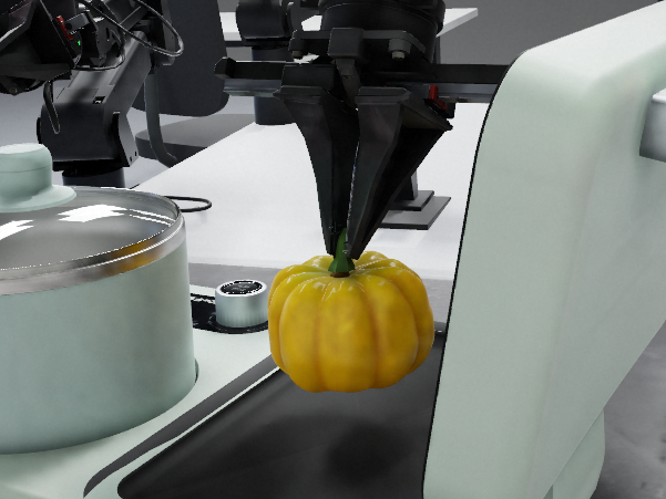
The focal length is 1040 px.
How much is the distance from the clear lid at (24, 243) to the yellow pumpkin at (346, 318), in inches? Digits only.
=> 6.1
Does the clear lid at (24, 243) or the point at (600, 258) sit farther from the camera?
=> clear lid at (24, 243)
Not the pixel distance, the real one: how far is the point at (600, 258) from the point at (506, 237), in inches? Digits only.
=> 1.9
